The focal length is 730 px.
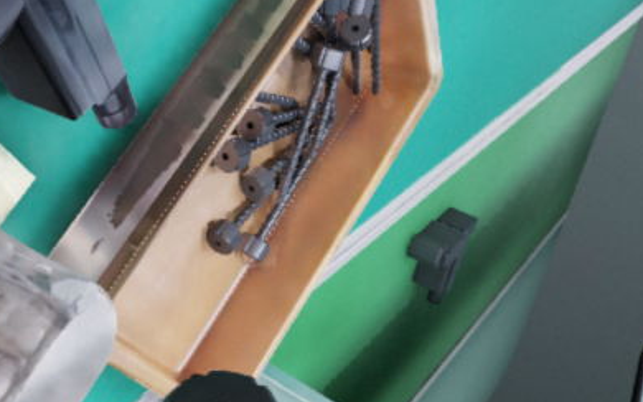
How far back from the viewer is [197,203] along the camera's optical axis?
54.1 cm

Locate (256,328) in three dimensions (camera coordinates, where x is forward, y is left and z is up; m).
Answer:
(0.624, 0.057, -0.110)

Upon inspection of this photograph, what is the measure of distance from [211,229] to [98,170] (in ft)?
0.452

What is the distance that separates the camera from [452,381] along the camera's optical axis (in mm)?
1785

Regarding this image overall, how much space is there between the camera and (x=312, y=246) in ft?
2.134

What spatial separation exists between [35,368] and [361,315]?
786 mm

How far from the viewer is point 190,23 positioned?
18.15 inches

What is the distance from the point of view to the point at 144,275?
51.7cm

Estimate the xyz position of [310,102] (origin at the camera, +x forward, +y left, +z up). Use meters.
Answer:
(0.584, 0.010, 0.078)

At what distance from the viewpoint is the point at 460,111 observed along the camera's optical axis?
101.1 centimetres

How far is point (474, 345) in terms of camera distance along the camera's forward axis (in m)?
1.830

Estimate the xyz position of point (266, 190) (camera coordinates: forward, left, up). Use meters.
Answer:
(0.570, 0.044, 0.008)

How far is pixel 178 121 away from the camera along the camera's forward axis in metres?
0.449

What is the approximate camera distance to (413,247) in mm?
1045

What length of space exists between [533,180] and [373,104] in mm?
1016
